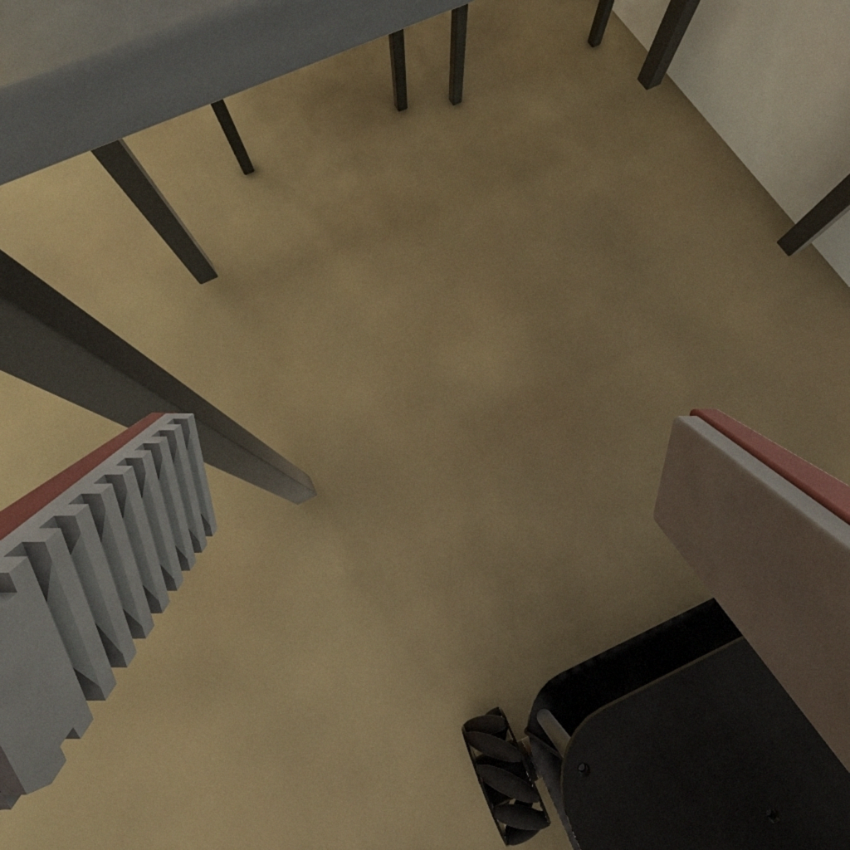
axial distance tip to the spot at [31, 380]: 0.20 m
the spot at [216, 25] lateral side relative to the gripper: left
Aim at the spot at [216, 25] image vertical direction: up
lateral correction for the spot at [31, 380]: left
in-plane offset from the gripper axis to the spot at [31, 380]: left 0.23 m; down 0.05 m
